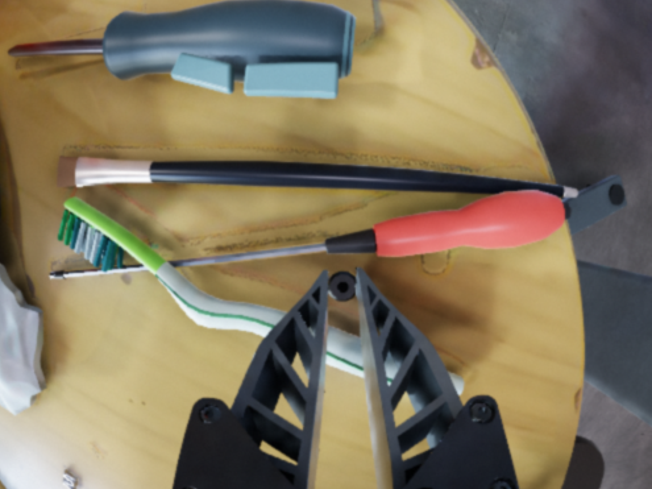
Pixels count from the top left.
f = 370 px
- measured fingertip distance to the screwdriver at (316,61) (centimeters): 7.8
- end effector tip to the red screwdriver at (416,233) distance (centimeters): 3.2
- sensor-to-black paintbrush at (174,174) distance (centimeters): 13.5
